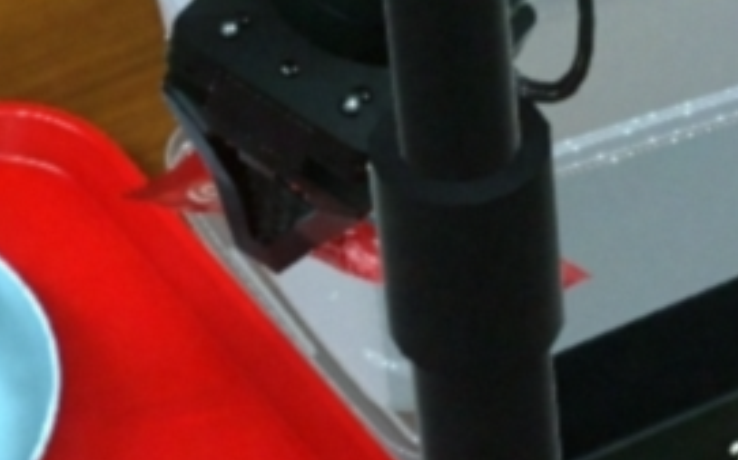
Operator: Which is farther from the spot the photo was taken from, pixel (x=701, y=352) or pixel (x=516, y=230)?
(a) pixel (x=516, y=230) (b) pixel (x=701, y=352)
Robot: (b)
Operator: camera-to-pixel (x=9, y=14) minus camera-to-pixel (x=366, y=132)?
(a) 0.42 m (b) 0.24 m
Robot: (a)
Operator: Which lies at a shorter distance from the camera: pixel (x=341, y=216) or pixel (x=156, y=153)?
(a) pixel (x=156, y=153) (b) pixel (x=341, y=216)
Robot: (b)
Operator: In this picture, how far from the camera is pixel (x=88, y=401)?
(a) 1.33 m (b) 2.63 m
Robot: (a)
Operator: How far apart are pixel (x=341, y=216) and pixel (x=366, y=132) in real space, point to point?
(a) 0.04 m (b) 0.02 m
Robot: (a)
